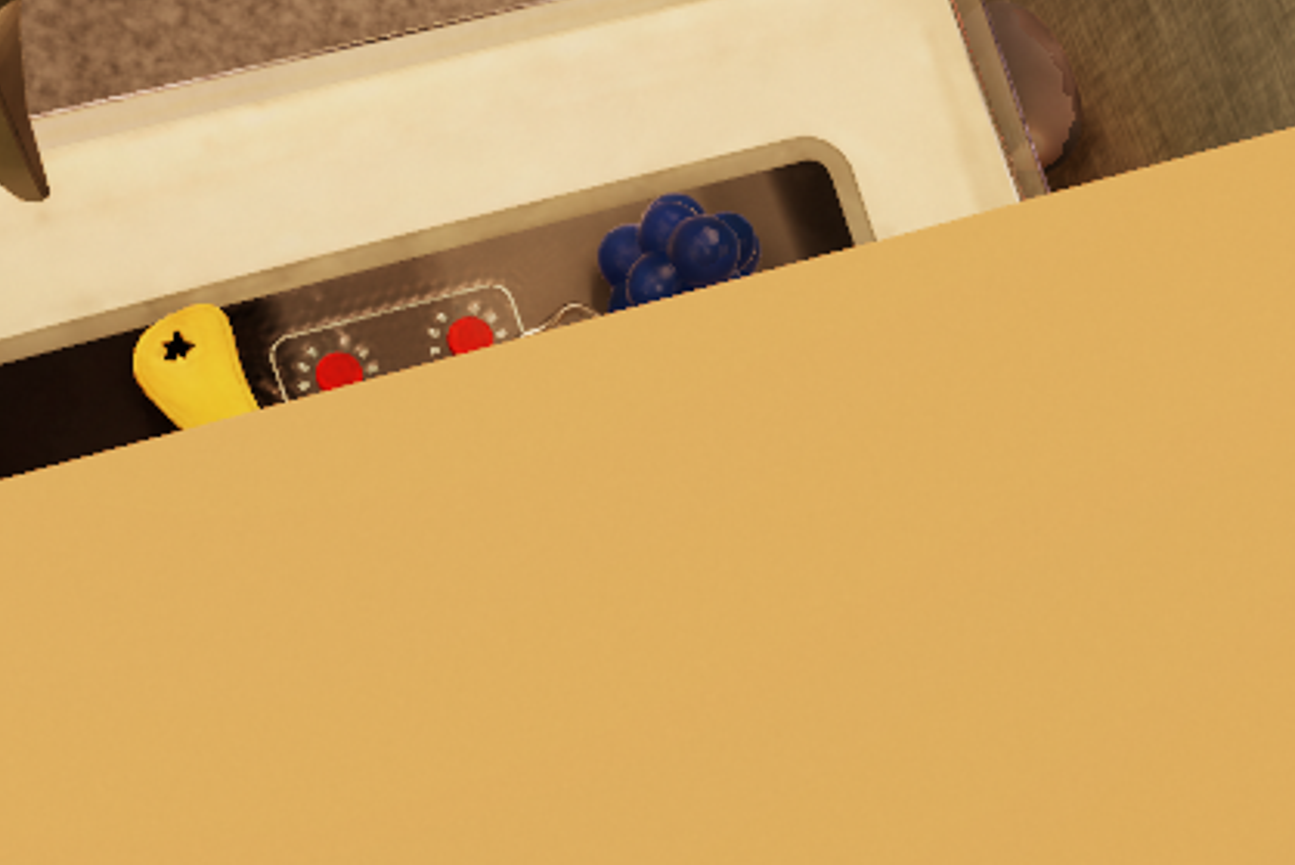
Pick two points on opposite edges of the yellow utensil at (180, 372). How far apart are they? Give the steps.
Actual size ~ 2.6 cm
Edges: (139, 387), (237, 353)
Size in pixels = sqrt((237 - 139)**2 + (387 - 353)**2) = 104 px
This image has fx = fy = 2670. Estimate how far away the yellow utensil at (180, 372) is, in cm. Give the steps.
Distance = focal length * actual size / size in pixels = 2670 * 2.6 / 104 = 66.8 cm
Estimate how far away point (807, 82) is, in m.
0.768
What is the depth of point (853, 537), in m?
0.280
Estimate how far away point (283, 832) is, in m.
0.258
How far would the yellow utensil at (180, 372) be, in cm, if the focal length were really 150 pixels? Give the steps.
Distance = focal length * actual size / size in pixels = 150 * 2.6 / 104 = 3.8 cm
